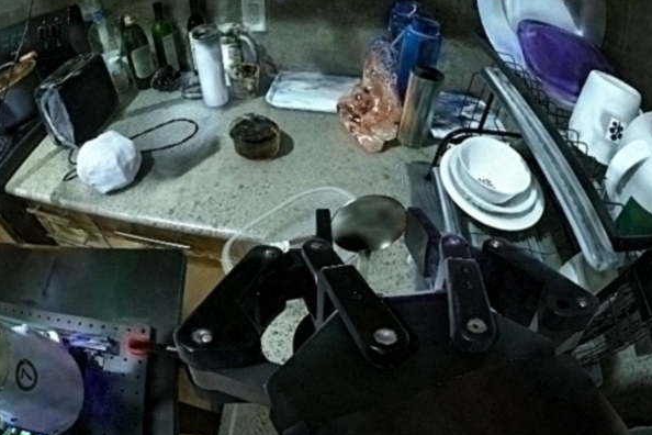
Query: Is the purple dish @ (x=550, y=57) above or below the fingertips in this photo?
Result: above
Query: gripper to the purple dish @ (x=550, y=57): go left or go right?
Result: right
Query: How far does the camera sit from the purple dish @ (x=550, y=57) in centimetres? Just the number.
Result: 33.8
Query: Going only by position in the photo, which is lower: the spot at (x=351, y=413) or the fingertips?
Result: the spot at (x=351, y=413)
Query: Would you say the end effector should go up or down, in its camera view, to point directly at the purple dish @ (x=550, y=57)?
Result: up
